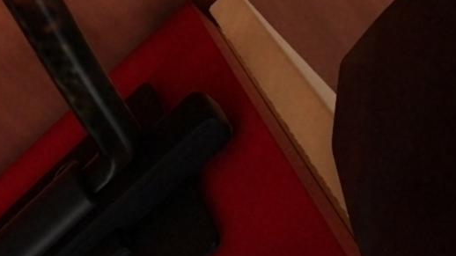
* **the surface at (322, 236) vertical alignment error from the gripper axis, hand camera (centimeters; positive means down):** +2.5
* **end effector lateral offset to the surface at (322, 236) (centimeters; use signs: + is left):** -2.5
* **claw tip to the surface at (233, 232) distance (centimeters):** 3.9
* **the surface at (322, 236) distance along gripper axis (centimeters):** 0.6
